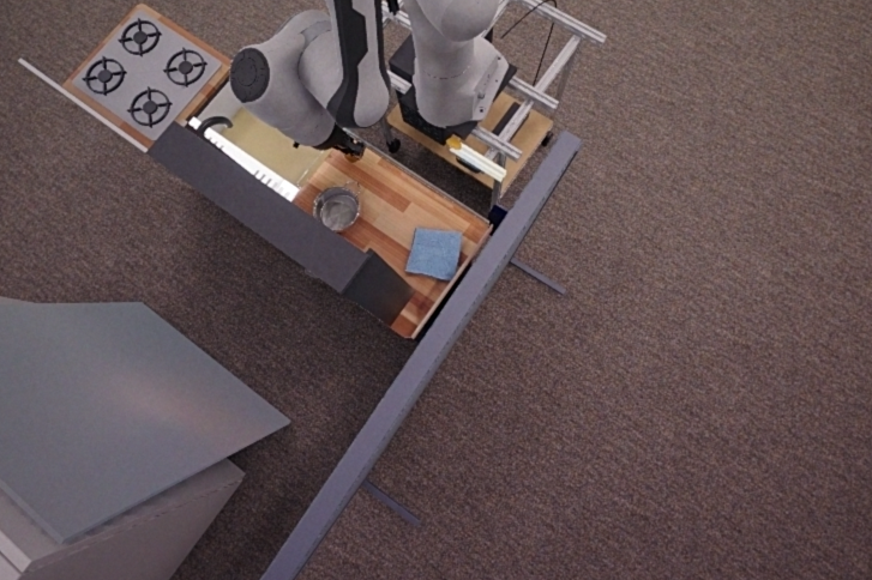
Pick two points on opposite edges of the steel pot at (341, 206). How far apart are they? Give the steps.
Real size: about 9.7 cm
Edge pixels: (313, 206), (359, 206)
Size in the image = 359 - 313 = 46 px
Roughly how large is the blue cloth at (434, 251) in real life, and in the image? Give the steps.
Real size: about 10.0 cm
Edge pixels: (411, 246), (458, 257)
Size in the image = sqrt((458 - 411)^2 + (257 - 246)^2) = 48 px
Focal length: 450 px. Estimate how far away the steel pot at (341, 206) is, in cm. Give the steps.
Distance from the camera = focal length * real size / size in the image = 450 * 9.7 / 46 = 94.9 cm
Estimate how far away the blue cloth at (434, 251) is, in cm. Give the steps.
Distance from the camera = focal length * real size / size in the image = 450 * 10.0 / 48 = 93.8 cm
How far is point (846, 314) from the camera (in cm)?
138.2
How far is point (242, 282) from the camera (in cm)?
150.5
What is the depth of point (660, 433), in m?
1.341
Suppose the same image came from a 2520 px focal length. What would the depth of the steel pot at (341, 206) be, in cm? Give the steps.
Distance from the camera = focal length * real size / size in the image = 2520 * 9.7 / 46 = 531.4 cm
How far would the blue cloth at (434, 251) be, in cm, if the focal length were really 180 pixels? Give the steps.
Distance from the camera = focal length * real size / size in the image = 180 * 10.0 / 48 = 37.5 cm
